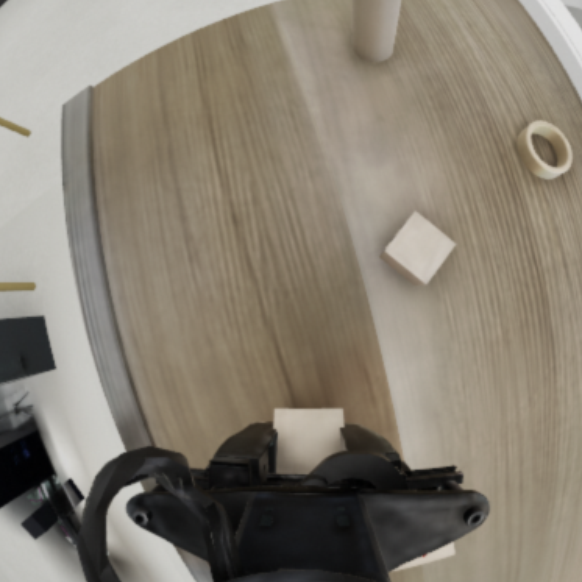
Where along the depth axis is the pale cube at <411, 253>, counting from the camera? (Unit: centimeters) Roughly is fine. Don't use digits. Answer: seventeen centimetres
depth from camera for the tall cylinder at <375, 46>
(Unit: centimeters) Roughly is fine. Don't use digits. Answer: eighteen centimetres
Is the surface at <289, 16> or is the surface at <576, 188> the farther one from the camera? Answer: the surface at <289, 16>
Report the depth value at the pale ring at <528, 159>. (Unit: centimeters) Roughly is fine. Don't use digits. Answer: seventeen centimetres
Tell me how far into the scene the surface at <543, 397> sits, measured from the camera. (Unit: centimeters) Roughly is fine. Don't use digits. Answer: eighteen centimetres
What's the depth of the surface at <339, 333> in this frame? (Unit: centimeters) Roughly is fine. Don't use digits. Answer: twenty centimetres
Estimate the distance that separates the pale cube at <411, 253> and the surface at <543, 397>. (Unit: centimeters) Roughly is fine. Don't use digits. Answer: fourteen centimetres
